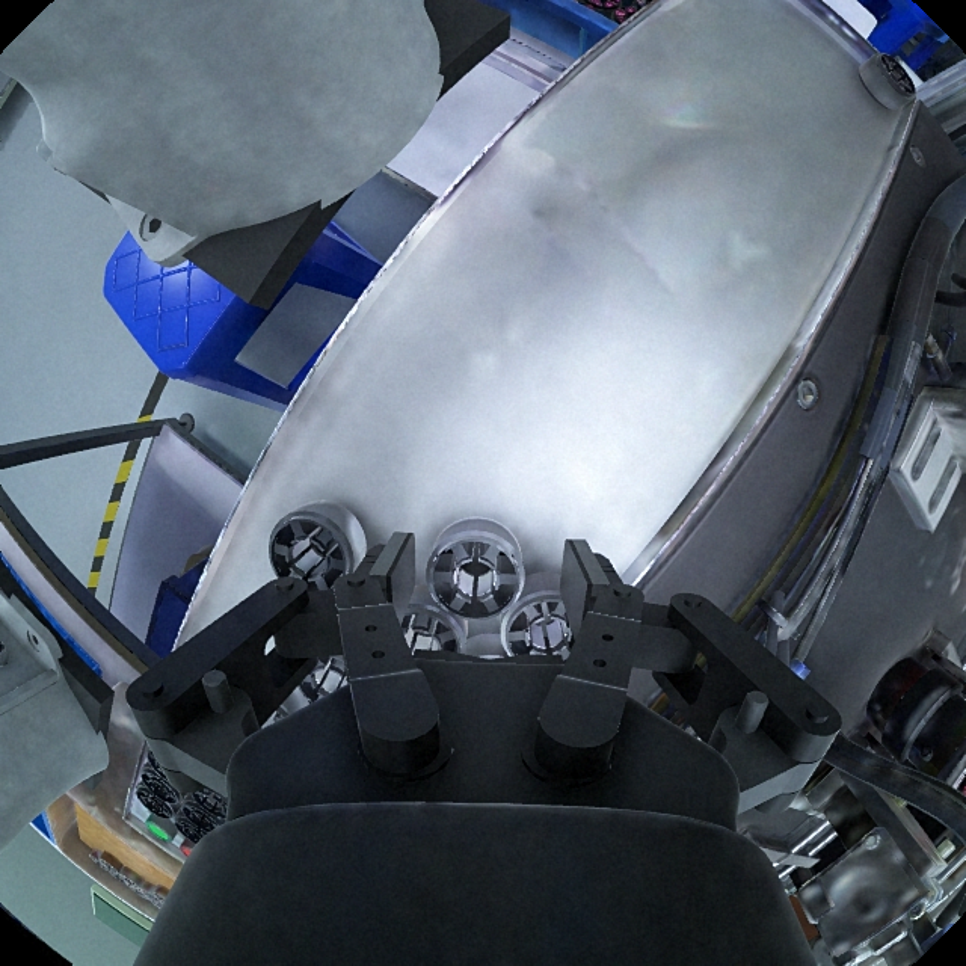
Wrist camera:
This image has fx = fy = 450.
Question: You're looking through the wrist camera. How would you move to aim straight at point (719, 142), in centimetres? Return JSON. Positive means left and down.
Answer: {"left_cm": -10.3, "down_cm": -17.9}

Question: In gripper coordinates, how is point (615, 95) offset from the fingertips, in centimetres? Return JSON. Count left and down and forward as positive.
Answer: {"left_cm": -5.5, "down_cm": -19.6, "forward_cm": 3.4}

Question: point (569, 203) relative to the jaws, all three axes please
I need it in centimetres. Return JSON. Count left and down and forward as positive.
Answer: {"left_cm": -3.1, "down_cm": -13.5, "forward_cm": 3.1}

Question: Point (719, 142) — depth, in centimetres? Return JSON.
Answer: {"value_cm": 13.9}

